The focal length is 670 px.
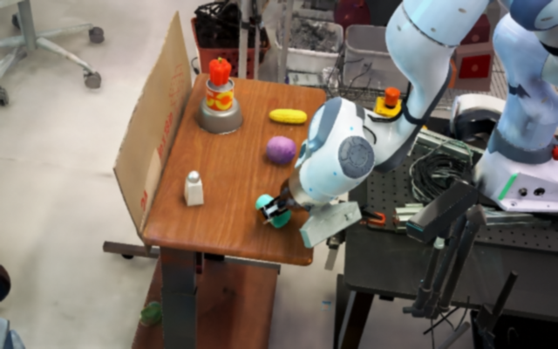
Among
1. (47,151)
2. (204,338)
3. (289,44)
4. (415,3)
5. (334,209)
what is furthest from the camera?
(289,44)

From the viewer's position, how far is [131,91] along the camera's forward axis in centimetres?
297.2

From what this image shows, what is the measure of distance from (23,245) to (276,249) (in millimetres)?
1263

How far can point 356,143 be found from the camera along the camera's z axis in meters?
1.119

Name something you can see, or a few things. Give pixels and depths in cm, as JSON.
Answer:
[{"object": "metal bowl", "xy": [214, 118], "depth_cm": 159.3}, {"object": "swivel chair", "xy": [27, 23], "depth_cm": 290.0}, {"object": "food can", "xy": [223, 99], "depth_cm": 157.9}, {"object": "shaker", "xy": [196, 189], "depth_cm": 140.6}]

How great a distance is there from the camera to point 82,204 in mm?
2447

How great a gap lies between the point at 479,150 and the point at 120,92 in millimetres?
1826

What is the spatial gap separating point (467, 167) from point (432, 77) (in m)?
0.491

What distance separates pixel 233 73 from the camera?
3014 millimetres

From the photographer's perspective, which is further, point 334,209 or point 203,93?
point 203,93

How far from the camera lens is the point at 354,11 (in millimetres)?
3025

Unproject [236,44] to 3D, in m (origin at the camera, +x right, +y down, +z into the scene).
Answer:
(-0.187, -0.572, 2.976)

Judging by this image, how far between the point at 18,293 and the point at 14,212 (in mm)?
367

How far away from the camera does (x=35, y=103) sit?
2.851m

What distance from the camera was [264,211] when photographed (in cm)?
130.3

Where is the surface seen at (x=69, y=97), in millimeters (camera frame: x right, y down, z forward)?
(-903, -332, 2902)

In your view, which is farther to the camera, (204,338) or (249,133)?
(204,338)

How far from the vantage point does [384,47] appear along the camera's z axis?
2.941 metres
